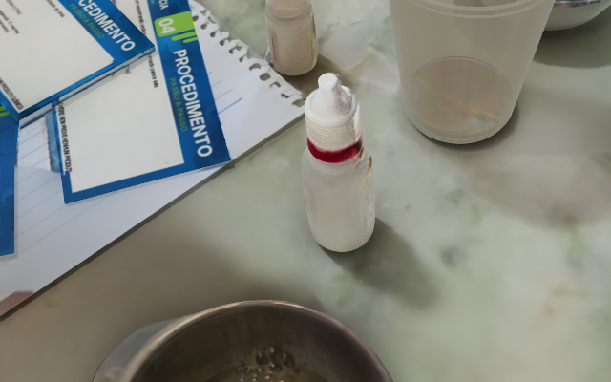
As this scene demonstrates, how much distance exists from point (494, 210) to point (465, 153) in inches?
1.22

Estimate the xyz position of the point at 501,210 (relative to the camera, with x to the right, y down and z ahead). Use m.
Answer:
(0.079, 0.008, 0.325)

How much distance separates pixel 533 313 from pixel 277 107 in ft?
0.472

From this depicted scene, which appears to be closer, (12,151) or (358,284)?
(358,284)

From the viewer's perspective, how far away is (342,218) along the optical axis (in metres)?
0.297

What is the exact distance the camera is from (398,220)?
0.326 m

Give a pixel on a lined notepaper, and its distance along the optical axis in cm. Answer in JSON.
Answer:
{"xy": [41, 228], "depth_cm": 33.5}

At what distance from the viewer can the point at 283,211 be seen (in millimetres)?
333

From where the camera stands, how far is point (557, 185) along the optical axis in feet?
1.082

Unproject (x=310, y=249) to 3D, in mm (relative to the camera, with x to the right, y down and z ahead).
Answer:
(2, 23, 321)

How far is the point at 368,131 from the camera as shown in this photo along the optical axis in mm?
355

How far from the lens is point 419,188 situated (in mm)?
334

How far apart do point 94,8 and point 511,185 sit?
0.225 meters

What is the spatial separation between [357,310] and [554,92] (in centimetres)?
13.9

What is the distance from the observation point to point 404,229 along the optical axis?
323 millimetres

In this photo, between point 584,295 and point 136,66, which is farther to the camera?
point 136,66

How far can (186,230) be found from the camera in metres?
0.331

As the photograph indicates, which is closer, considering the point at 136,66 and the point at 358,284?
the point at 358,284

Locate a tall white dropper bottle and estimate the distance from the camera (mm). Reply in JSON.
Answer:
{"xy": [327, 199], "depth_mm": 289}
